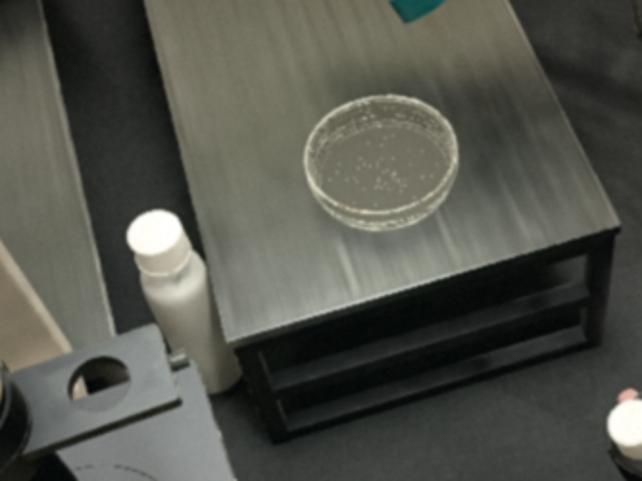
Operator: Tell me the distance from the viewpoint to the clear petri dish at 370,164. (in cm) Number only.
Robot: 77.1
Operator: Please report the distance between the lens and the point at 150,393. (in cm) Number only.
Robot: 48.8
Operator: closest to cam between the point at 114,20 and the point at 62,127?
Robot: point at 62,127
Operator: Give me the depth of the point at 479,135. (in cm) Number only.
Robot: 80.2
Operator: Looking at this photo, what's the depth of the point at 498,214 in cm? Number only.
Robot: 76.0
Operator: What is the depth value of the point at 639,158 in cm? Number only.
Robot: 95.9
